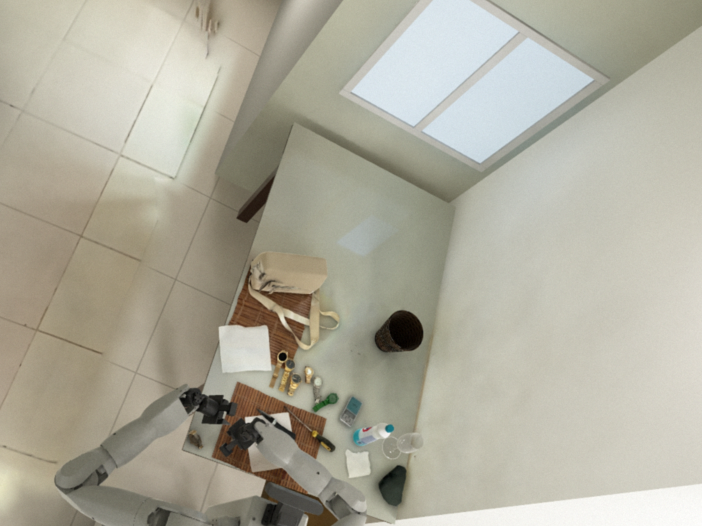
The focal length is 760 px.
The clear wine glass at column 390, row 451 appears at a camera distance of 3.23 m.
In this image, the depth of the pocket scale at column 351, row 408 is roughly 3.20 m.
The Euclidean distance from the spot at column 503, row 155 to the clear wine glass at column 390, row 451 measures 1.44 m.
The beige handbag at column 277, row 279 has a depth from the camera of 3.11 m.
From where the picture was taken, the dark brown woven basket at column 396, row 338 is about 3.44 m away.
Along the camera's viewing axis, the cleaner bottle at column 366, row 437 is 3.09 m out.
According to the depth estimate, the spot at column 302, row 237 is 3.40 m from the camera.
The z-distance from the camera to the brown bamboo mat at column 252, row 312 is 3.16 m.
